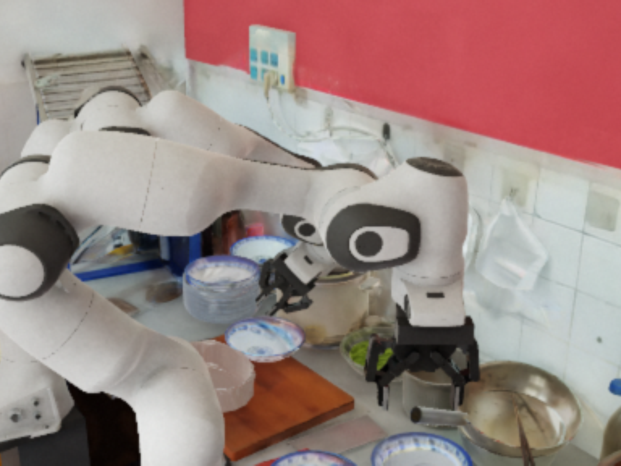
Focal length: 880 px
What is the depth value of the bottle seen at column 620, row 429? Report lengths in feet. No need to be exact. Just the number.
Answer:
5
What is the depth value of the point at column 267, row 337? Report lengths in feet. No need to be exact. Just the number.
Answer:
7
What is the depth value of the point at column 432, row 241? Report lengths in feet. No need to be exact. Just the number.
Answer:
3
